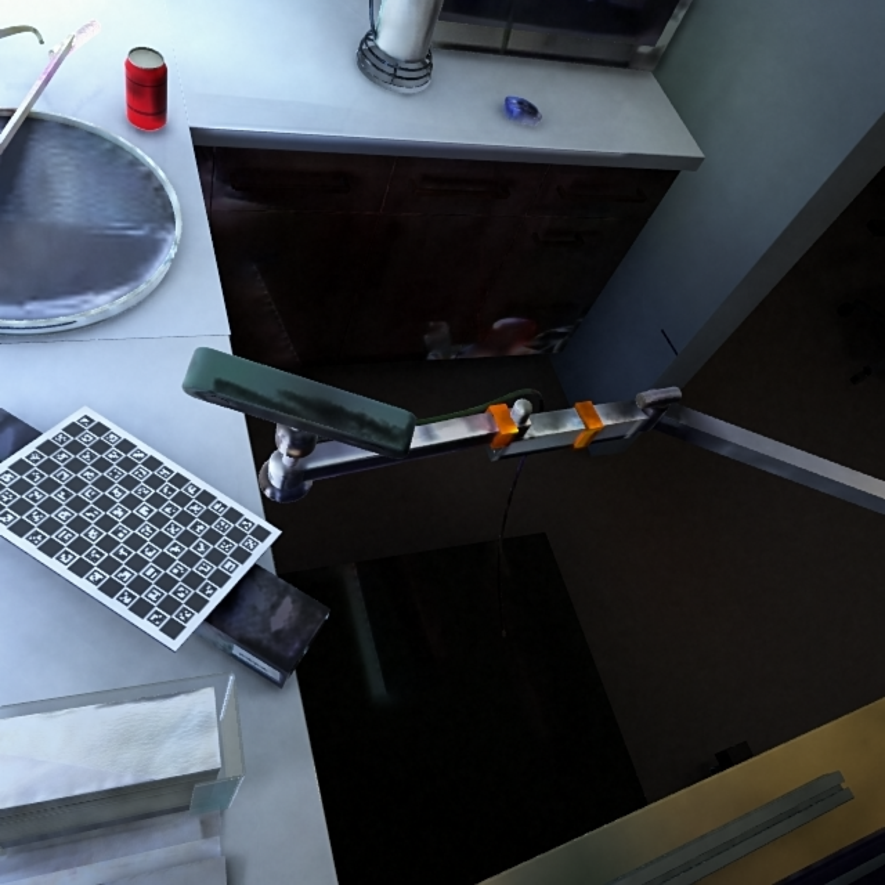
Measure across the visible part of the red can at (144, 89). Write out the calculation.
True size ≈ 6.5 cm
Endpoints: (126, 89), (167, 89)
Size in the image = 167 - 126 = 41 px
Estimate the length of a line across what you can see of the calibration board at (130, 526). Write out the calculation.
True size ≈ 29.8 cm
Endpoints: (18, 452), (229, 593)
Size in the image = √((229 - 18)² + (593 - 452)²) = 254 px
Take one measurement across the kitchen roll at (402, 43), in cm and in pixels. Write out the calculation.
True size ≈ 13.9 cm
Endpoints: (363, 37), (428, 47)
Size in the image = √((428 - 363)² + (47 - 37)²) = 66 px
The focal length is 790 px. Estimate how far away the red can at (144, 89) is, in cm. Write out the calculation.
Depth = focal length · true size / size in the image = 790 · 6.5 / 41 = 125.2 cm
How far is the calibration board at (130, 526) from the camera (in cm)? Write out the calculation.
Depth = focal length · true size / size in the image = 790 · 29.8 / 254 = 92.7 cm
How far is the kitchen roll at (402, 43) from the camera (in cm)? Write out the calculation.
Depth = focal length · true size / size in the image = 790 · 13.9 / 66 = 166.4 cm
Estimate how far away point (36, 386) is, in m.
1.052
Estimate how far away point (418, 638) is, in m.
1.934
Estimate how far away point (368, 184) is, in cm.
166.4
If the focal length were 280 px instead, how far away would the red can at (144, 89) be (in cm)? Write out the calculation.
Depth = focal length · true size / size in the image = 280 · 6.5 / 41 = 44.4 cm
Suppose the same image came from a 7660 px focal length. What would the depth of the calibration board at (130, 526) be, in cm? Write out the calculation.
Depth = focal length · true size / size in the image = 7660 · 29.8 / 254 = 898.7 cm
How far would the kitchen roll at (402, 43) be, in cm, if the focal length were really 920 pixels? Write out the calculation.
Depth = focal length · true size / size in the image = 920 · 13.9 / 66 = 193.8 cm
